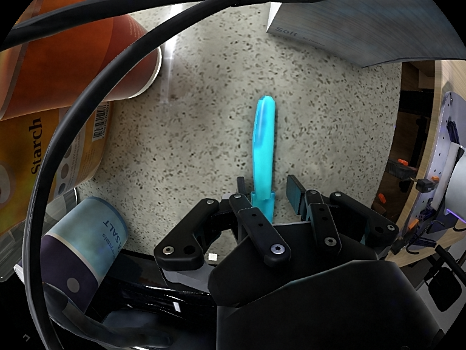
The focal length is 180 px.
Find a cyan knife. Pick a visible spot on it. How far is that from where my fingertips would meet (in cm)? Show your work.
Where the fingertips would meet: at (265, 184), depth ≈ 17.0 cm
Cyan knife: at (266, 137), depth ≈ 15.1 cm
Forward = object depth - fingertip depth = 15.1 - 17.0 = -1.9 cm
Right of the fingertips ≈ -0.2 cm
Down from the fingertips ≈ -4.1 cm
Distance = √(forward² + right² + down²) = √((-1.9)² + (-0.2)² + (-4.1)²) = 4.5 cm
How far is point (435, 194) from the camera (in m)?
0.260
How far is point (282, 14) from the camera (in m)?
0.089
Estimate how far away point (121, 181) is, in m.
0.181
